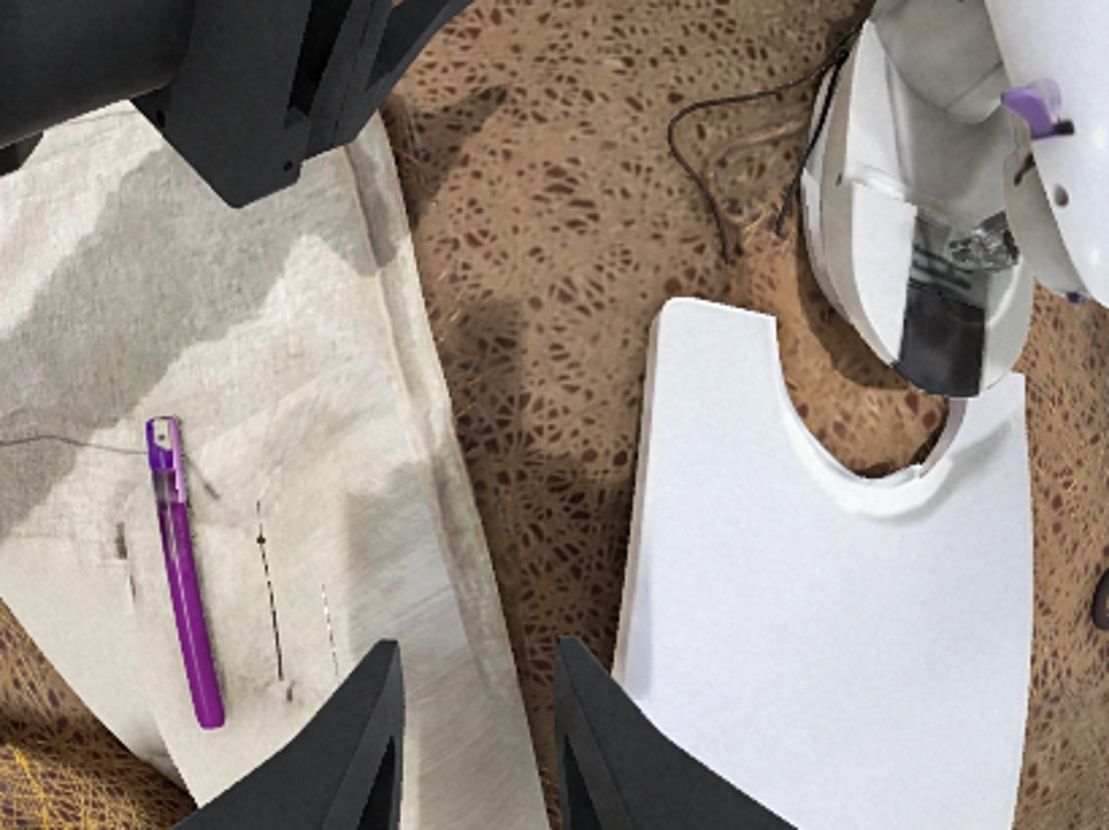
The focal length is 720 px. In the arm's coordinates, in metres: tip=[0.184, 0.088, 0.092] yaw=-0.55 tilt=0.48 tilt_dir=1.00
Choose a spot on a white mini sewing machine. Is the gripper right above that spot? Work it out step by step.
White mini sewing machine: at (1088, 123)
Spot straight below the gripper: (474, 533)
Offset right in the image ≈ 0.170 m
Offset up in the image ≈ 0.113 m
Image right, in the arm's axes = (cos(yaw), sin(yaw)) = (cos(-0.55), sin(-0.55)) = (0.853, -0.523)
Image up, in the arm's axes = (-sin(yaw), cos(yaw)) = (0.523, 0.853)
Move = offset right × image right + offset up × image up = 0.170 × (0.853, -0.523) + 0.113 × (0.523, 0.853) = (0.204, 0.007) m
Goal = tip + move = (0.184, 0.088) + (0.204, 0.007) = (0.388, 0.095) m
Length of the move = √(0.204² + 0.007²) = 0.204 m
Lined up (within 0.02 m)? 0.204 ≥ 0.02, so no
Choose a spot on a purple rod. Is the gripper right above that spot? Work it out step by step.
Purple rod: at (163, 450)
Spot straight below the gripper: (474, 533)
Offset right in the image ≈ -0.126 m
Offset up in the image ≈ 0.035 m
Image right, in the arm's axes = (cos(yaw), sin(yaw)) = (cos(-0.55), sin(-0.55)) = (0.853, -0.523)
Image up, in the arm's axes = (-sin(yaw), cos(yaw)) = (0.523, 0.853)
Move = offset right × image right + offset up × image up = -0.126 × (0.853, -0.523) + 0.035 × (0.523, 0.853) = (-0.089, 0.096) m
Goal = tip + move = (0.184, 0.088) + (-0.089, 0.096) = (0.095, 0.184) m
Length of the move = √((-0.089)² + 0.096²) = 0.131 m
Lined up (within 0.02 m)? 0.131 ≥ 0.02, so no
